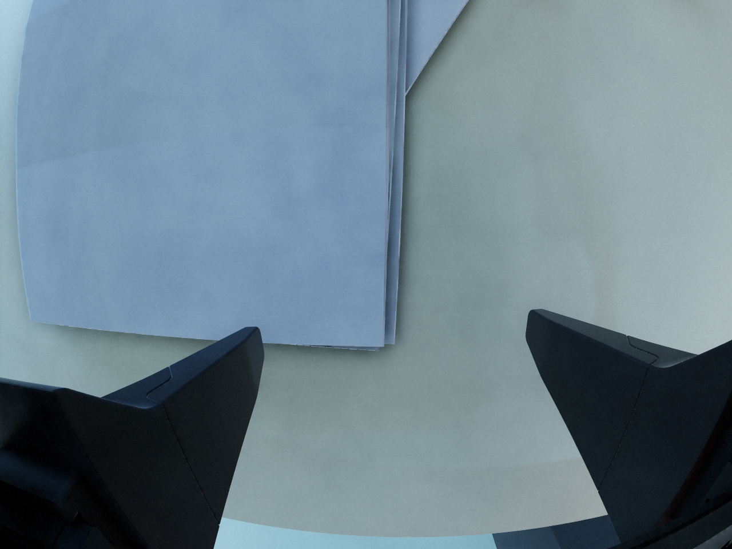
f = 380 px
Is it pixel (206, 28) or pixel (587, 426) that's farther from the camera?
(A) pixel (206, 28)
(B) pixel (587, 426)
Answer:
(A)
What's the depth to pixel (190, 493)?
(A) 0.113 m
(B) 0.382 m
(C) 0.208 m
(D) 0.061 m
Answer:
(D)
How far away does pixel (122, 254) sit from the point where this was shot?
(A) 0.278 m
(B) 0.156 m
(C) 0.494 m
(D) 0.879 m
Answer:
(B)
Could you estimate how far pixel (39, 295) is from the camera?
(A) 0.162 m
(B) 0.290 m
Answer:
(A)
